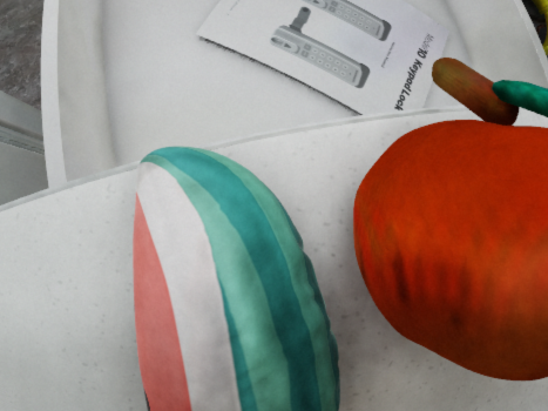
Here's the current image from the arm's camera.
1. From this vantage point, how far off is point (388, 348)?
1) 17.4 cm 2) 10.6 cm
2) 10.6 cm
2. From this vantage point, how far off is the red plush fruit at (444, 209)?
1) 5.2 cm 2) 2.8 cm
1) 5.2 cm
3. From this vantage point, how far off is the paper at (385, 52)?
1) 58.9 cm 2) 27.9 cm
2) 27.9 cm
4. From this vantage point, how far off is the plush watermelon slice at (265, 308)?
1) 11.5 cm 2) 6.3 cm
2) 6.3 cm
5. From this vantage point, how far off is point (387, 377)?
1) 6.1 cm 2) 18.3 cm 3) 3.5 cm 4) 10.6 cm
4) 10.6 cm
